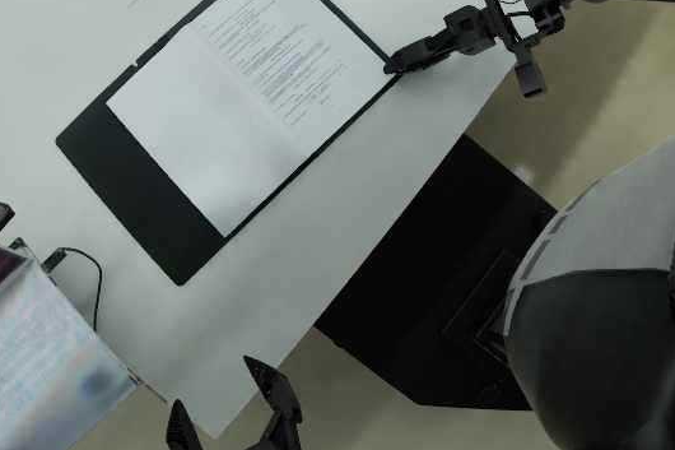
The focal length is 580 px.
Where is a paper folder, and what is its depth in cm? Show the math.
Pixel: (210, 130)
Edges: (114, 215), (335, 5)
Apparent span = √((335 − 114)² + (215 − 5)²) = 305 px
True span ≈ 49.0 cm
Depth = focal length × true span / apparent span = 580 × 49.0 / 305 = 93.2 cm
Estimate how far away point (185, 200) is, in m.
0.870
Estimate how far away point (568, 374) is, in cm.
33.7
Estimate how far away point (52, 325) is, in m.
0.700
